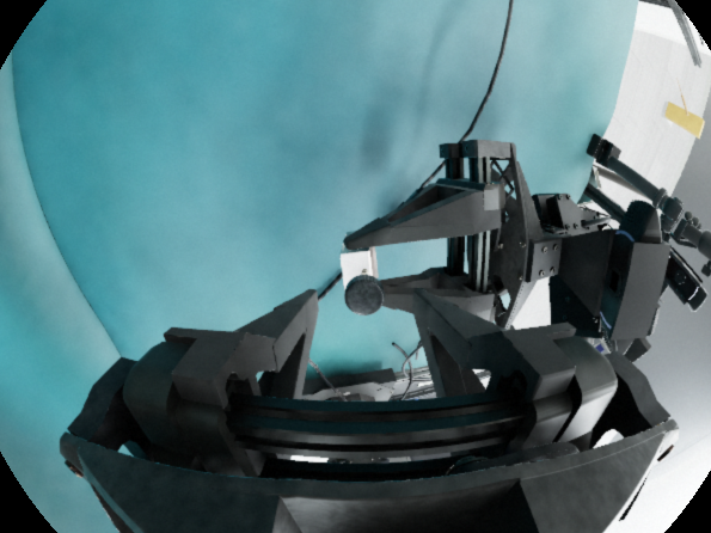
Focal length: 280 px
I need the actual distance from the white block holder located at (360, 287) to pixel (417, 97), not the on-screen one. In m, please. Roughly 0.177 m.
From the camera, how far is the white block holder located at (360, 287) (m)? Roughly 0.128 m.
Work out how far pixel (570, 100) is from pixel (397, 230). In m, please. Roughly 0.299 m.
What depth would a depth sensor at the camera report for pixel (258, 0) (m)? Roughly 0.124 m.
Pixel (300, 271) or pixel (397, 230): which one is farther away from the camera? Pixel (300, 271).
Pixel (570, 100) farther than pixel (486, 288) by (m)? Roughly 0.049 m.
